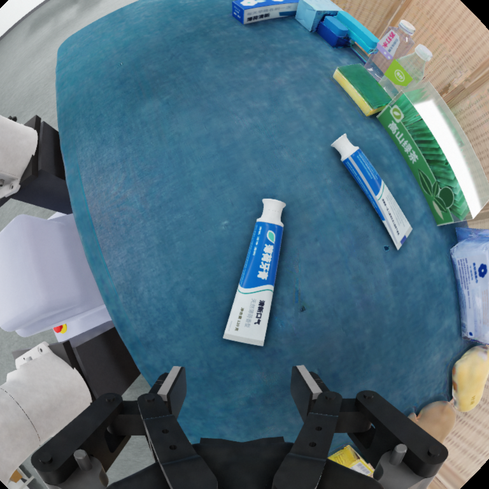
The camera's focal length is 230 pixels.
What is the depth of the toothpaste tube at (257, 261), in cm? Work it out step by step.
Physical span ≈ 20.1 cm
Edge pixels: (242, 342), (270, 198)
Span in pixels = √((270 - 242)² + (342 - 198)²) = 147 px
Distance = focal length × physical span / span in pixels = 230 × 20.1 / 147 = 31.4 cm
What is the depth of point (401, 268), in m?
0.314
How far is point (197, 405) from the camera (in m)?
0.304
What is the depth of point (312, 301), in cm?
31.4
